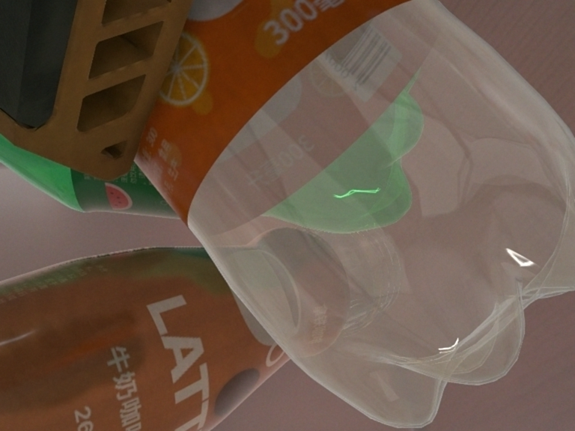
In the actual world, point column 181, row 157 is how far from point column 196, row 14? 2.2 cm
In the actual world, point column 230, row 46 is how far from point column 115, row 83? 1.8 cm
In the actual world, point column 163, row 291 is how far from point column 226, row 378? 2.8 cm
Given 30 cm, is point column 230, row 46 nearer the camera than that? Yes
Let me know whether point column 115, row 83 is farther from the camera than 5 cm. Yes
I wonder if point column 313, row 28 is further away from the camera than point column 226, row 378. No
Determine whether point column 196, row 14 is located at a distance greater than 8 cm from the camera. Yes
10 cm — is point column 163, row 291 closer than that to the camera? No
